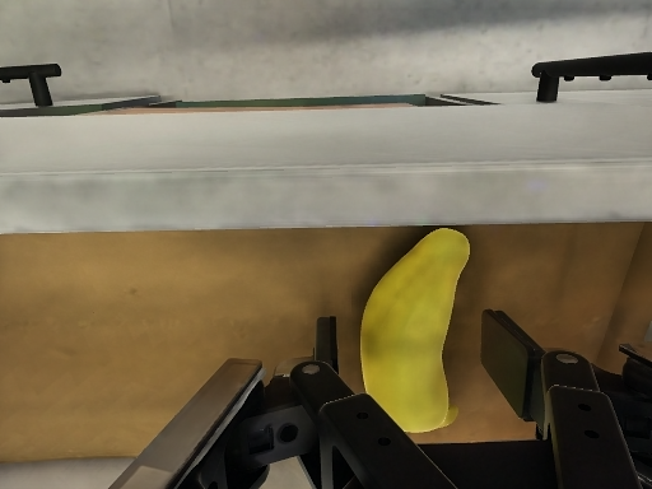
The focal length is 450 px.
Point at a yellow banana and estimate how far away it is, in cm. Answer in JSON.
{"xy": [399, 335], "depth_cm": 15.2}
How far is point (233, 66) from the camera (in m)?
0.597
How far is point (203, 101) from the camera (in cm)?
58.8
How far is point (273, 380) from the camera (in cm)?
12.6
